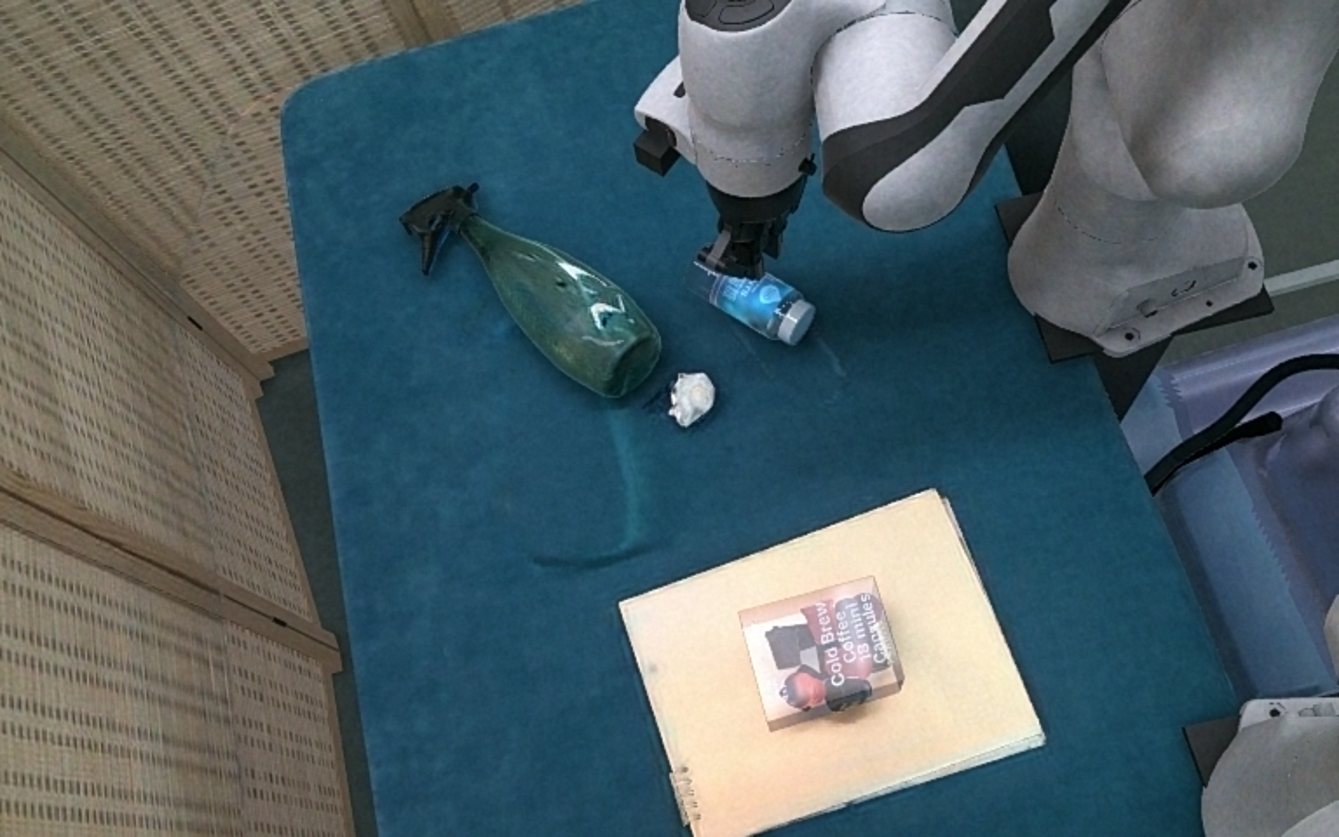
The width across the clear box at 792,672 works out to 0.112 m.
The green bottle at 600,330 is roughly 0.084 m across.
